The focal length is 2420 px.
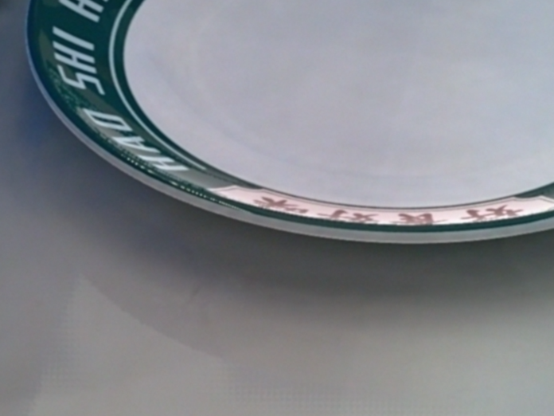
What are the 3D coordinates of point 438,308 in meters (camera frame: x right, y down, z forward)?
(0.035, 0.022, 0.523)

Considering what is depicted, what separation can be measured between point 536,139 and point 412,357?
7.6 cm

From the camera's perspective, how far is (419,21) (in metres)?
0.603

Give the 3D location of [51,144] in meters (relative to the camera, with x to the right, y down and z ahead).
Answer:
(-0.054, -0.015, 0.575)

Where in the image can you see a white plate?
[353, 41]

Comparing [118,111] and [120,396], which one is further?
[118,111]

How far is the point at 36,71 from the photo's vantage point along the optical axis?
1.840 feet

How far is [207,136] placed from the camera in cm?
56.2

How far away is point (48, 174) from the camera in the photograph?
566mm

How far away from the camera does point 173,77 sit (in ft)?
1.912

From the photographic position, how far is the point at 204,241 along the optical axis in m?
0.543

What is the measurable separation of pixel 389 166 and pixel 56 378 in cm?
9.7

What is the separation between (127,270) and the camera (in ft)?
1.756

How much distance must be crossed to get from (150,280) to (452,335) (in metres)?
0.068

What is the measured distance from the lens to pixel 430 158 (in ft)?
1.821

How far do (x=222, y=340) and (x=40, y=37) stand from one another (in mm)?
100

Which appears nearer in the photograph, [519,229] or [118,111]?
[519,229]

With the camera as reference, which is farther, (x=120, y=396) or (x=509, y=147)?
(x=509, y=147)
